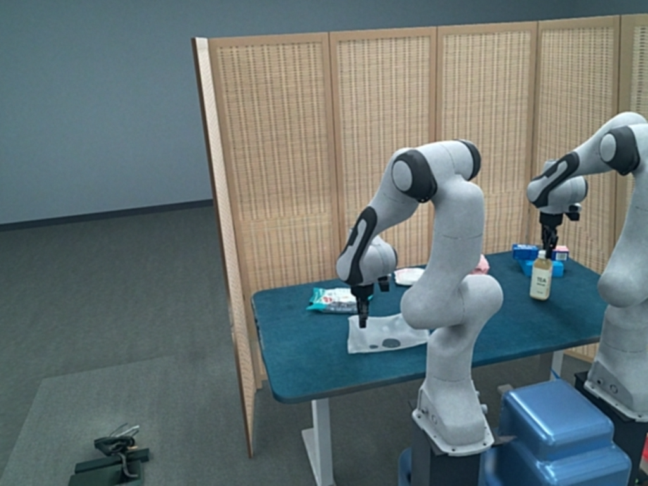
I'd like the distance from the camera to pixel (362, 255).

I'd estimate 1.35 m.

I'd like the distance from the camera to pixel (623, 402).

I'd estimate 1.32 m.

I'd like the distance from the camera to pixel (463, 164).

I'd estimate 1.12 m.

